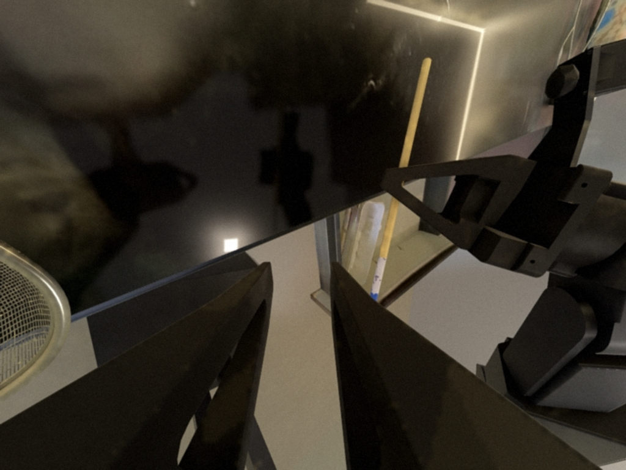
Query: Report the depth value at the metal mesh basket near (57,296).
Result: 10.2 centimeters from the camera.
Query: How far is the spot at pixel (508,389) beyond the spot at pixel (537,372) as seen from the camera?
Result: It's 3.6 centimeters deeper.
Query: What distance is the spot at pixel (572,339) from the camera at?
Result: 16.7 centimeters from the camera.
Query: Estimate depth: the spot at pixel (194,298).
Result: Somewhere near 82.1 centimeters.
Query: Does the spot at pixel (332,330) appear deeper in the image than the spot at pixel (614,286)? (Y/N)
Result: N
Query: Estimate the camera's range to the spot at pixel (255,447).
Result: Maybe 56.3 centimeters.
